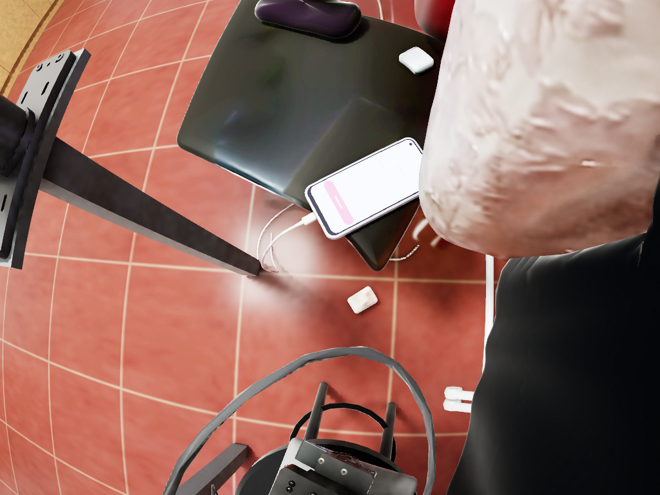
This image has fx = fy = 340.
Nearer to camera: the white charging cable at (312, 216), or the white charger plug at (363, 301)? the white charging cable
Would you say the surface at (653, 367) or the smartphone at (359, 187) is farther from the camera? the smartphone at (359, 187)
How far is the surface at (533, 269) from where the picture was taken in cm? 25 cm
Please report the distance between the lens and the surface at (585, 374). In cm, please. 15 cm
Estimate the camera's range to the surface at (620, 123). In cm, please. 12 cm
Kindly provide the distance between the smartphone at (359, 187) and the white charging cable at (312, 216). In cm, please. 7 cm
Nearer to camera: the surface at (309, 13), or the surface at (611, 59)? the surface at (611, 59)
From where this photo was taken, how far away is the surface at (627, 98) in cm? 11 cm
